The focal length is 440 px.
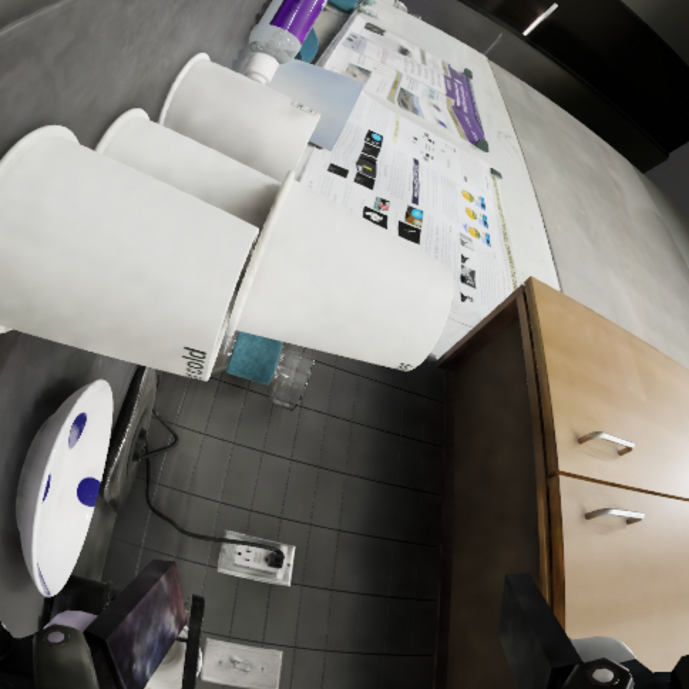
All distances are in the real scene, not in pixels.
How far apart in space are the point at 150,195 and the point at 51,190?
0.03m

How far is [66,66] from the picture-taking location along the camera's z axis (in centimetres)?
11.1

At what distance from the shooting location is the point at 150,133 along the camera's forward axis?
0.593ft

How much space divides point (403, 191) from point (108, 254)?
4.714ft

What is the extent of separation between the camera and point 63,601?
0.801 ft

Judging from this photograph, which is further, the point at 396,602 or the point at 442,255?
the point at 442,255

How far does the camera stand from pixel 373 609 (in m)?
0.60

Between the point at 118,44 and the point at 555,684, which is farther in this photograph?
the point at 118,44

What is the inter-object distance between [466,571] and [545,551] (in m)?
0.23

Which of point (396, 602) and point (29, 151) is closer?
point (29, 151)

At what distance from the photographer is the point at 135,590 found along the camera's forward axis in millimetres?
87

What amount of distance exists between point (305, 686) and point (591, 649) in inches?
24.65

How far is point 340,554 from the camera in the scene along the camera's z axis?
63.6 centimetres

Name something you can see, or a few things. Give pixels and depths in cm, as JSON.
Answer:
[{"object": "white plate", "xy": [53, 513], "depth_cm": 22.8}, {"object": "cabinet door", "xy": [595, 382], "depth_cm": 61.5}, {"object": "white cup", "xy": [70, 245], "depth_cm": 11.1}]

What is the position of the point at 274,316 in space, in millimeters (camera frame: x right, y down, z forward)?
(-29, -11, 181)

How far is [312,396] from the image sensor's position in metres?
0.76

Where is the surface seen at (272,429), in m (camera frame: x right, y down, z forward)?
(-0.118, 0.137, 0.704)

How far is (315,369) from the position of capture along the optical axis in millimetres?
794
